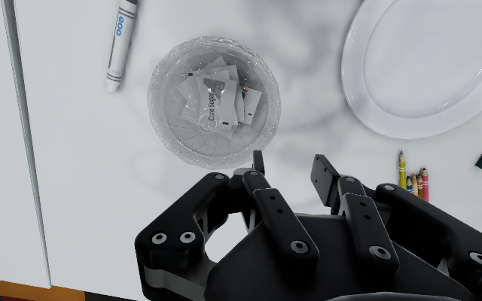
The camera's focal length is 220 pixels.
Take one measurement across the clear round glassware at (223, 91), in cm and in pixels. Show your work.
True span ≈ 12.4 cm
Opposite edges: (167, 148), (260, 56)
Span in the image = sqrt((260 - 167)^2 + (148 - 56)^2) = 131 px
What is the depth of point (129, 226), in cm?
34.6
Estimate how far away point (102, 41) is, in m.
0.241
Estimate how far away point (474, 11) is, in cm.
22.3
